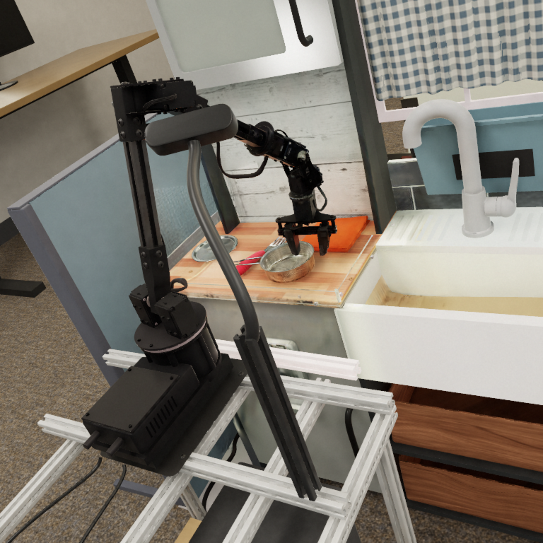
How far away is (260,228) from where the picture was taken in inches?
45.50

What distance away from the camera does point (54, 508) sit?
4.597ft

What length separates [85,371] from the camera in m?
1.86

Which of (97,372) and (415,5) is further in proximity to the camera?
(97,372)

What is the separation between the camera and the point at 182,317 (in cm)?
70.0

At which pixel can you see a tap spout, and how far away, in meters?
(466, 133), 0.828 meters

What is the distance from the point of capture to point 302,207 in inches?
35.64

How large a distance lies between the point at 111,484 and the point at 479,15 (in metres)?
1.27

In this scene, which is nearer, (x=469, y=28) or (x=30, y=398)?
(x=469, y=28)

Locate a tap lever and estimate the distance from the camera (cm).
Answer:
(506, 203), 86.3 cm

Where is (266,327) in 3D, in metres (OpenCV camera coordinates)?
(-0.009, 0.099, 1.007)

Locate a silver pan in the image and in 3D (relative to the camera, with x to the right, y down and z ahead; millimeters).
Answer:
(274,263), at (6, -14, 1016)

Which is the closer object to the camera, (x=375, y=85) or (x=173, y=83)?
(x=173, y=83)

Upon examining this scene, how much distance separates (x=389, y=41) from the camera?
866 mm

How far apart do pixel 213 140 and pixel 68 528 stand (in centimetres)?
114.6

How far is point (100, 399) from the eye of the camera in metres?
0.71

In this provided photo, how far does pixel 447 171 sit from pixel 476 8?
0.788 feet

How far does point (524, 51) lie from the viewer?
0.80 m

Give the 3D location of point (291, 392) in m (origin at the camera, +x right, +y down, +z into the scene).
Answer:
(0.026, 0.159, 0.752)

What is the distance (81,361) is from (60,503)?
58.5 centimetres
